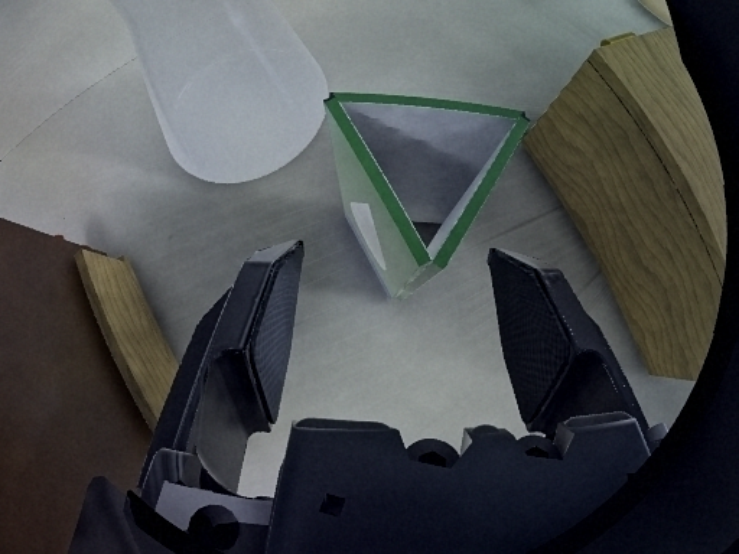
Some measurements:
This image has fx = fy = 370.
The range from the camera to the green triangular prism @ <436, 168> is 0.11 m.
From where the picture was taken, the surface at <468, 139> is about 0.09 m away.
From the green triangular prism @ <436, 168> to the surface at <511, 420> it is 0.12 m.
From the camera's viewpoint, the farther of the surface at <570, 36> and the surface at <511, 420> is the surface at <570, 36>.
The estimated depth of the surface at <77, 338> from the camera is 0.10 m.
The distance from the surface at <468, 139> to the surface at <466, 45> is 0.14 m.
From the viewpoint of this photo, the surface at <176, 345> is 0.16 m away.
